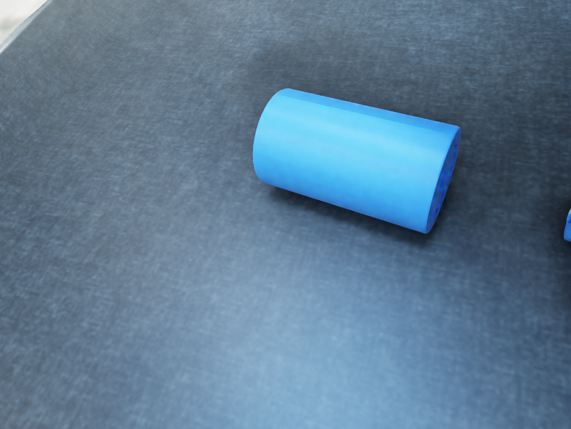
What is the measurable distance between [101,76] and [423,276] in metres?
0.18

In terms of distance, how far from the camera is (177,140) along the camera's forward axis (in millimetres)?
194

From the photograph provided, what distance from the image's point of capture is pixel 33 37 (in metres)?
0.26

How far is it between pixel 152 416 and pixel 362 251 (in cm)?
7.8

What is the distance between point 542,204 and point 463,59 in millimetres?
77

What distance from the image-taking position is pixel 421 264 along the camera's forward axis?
14.5cm

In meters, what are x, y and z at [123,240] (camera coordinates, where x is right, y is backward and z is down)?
(-0.058, -0.169, 0.009)

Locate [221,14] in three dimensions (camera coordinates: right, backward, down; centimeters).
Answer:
(-3.3, -24.3, -10.4)

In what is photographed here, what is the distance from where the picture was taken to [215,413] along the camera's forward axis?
0.425 feet

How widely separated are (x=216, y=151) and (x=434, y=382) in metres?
0.12

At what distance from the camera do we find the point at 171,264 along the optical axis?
160 millimetres

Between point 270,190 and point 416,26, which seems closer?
point 270,190

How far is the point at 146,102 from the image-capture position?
0.21 meters

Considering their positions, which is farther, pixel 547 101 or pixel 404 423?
pixel 547 101

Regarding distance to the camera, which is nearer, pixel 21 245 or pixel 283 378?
pixel 283 378

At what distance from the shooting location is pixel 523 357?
0.409 ft

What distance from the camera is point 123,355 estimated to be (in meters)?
0.14
